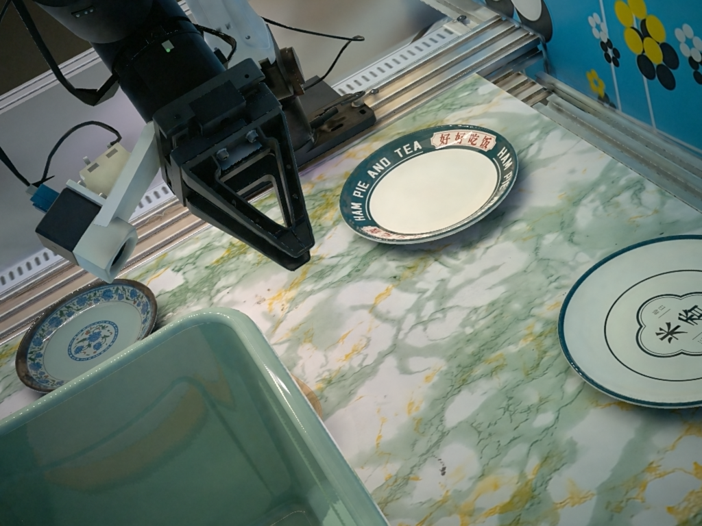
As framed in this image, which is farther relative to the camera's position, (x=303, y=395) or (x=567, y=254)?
(x=567, y=254)

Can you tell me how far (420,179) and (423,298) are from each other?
6.78 inches

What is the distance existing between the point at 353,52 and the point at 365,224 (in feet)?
1.211

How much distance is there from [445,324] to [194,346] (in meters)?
0.268

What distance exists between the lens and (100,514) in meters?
0.722

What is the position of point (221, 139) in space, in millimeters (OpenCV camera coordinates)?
(-71, -68, 566)

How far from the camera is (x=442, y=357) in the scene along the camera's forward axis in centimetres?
85.9

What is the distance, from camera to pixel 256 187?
1.127 m

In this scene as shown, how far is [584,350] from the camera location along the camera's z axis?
2.622 feet

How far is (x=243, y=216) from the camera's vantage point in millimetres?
569

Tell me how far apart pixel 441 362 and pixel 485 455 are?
10.8 centimetres

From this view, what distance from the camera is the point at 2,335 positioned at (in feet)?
3.549

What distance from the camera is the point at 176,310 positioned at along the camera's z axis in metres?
1.021

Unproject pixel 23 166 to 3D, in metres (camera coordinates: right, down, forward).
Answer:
(-0.431, -0.128, 1.352)

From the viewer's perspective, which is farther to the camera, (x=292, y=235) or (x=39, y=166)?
(x=39, y=166)

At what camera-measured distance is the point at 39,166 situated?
1338 millimetres

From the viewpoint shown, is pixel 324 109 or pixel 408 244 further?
pixel 324 109
